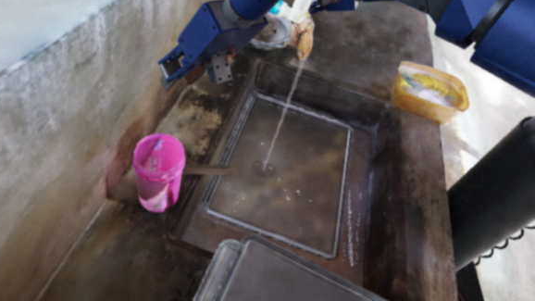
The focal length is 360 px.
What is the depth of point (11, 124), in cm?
37.9
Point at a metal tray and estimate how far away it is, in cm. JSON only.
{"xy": [319, 158], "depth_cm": 101.6}
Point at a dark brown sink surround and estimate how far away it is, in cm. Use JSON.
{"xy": [388, 209], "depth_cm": 81.3}
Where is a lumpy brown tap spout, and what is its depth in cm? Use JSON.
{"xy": [304, 29], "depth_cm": 64.4}
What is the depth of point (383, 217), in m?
0.82
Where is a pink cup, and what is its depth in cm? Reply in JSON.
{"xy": [155, 151], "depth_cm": 68.8}
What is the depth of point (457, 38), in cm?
21.4
